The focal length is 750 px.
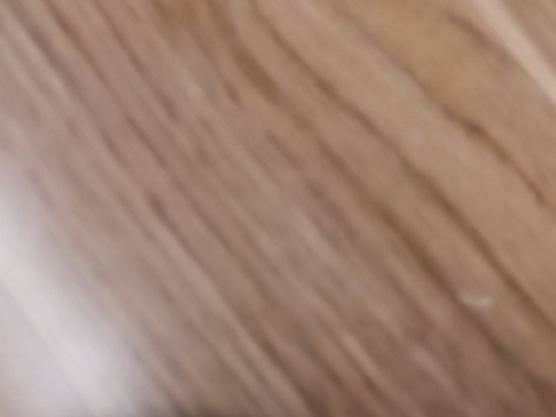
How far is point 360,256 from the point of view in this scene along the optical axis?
144mm

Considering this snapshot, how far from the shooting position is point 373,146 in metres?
0.148

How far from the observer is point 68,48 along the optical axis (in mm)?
139

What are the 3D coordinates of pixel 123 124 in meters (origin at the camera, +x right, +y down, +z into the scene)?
(-0.029, -0.016, 0.139)

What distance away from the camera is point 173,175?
139mm

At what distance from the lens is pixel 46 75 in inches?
5.42

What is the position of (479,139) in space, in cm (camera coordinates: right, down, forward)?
(3.9, -1.4, 15.2)

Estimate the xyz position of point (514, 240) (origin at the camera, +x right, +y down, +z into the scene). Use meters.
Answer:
(0.044, 0.006, 0.150)

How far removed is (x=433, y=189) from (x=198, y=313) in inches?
2.01

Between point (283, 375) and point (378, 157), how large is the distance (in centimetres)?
4.5

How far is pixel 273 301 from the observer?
139mm

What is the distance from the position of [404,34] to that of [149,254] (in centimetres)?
6.7

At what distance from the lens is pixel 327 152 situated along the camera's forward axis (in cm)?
14.6

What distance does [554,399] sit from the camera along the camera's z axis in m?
0.146

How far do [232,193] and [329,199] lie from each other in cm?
1.9

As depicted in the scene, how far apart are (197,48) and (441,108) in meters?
0.049

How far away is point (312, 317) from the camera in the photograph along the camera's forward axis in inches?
5.52

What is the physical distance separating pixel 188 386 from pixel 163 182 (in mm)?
38
